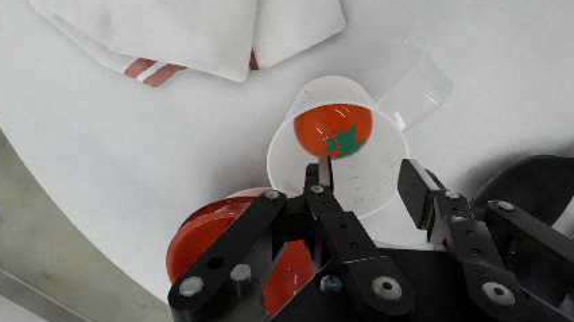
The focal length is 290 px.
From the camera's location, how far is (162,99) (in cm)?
25.4

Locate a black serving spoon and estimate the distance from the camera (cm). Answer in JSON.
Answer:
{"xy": [518, 182], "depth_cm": 24.6}

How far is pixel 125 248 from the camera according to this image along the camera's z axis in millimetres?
358

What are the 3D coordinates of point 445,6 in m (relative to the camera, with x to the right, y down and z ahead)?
(0.111, -0.108, 0.189)

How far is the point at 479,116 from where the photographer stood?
0.734 feet

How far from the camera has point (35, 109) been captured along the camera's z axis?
0.909 feet

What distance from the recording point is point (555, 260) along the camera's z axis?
0.087 metres

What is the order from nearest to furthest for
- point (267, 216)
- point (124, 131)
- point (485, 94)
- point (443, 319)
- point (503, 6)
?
point (443, 319)
point (267, 216)
point (503, 6)
point (485, 94)
point (124, 131)

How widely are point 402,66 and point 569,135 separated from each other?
0.153 m

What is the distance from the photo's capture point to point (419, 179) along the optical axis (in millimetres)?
132

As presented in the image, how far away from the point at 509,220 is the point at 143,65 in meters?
0.259

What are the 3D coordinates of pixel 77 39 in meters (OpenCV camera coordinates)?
(-0.163, -0.096, 0.234)

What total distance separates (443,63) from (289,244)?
21.3cm

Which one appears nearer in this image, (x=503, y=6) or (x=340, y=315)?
(x=340, y=315)

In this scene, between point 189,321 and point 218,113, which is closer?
point 189,321

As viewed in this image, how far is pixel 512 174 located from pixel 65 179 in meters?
0.434

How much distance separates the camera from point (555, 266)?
0.087 m

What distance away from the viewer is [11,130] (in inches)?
11.50
